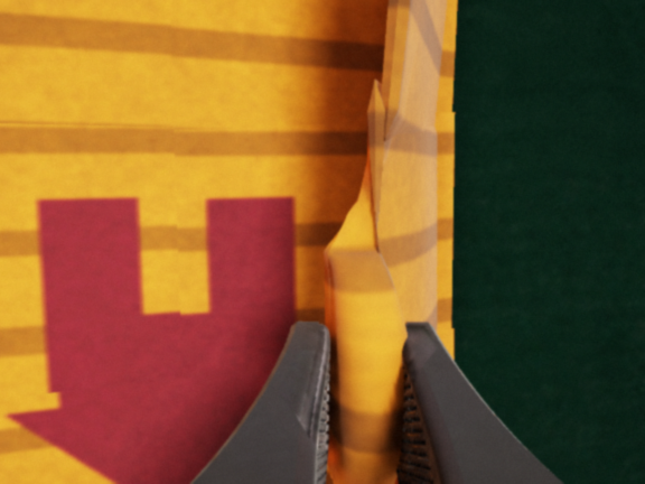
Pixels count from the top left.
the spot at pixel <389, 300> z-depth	113 millimetres.
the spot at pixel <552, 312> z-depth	226 millimetres.
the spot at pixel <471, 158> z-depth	211 millimetres.
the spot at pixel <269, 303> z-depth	192 millimetres.
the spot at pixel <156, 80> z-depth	176 millimetres.
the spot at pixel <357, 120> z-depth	193 millimetres.
